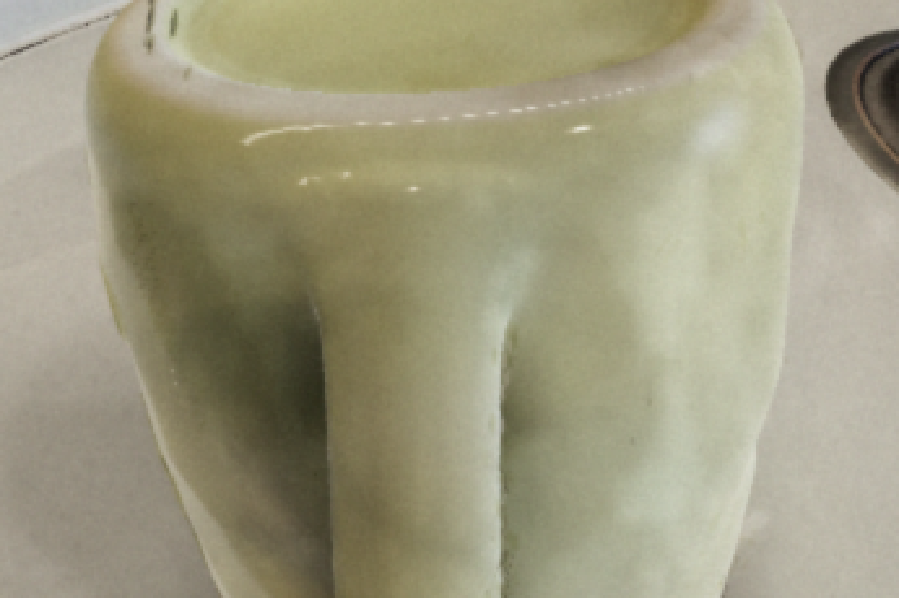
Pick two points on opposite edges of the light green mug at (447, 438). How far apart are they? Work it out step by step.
Real size ≈ 7.0 cm
Edges: (148, 423), (755, 455)
Apparent size = sqrt((755 - 148)^2 + (455 - 423)^2) = 608 px
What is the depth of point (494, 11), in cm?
9.6
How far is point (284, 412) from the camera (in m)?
0.087
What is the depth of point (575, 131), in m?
0.074
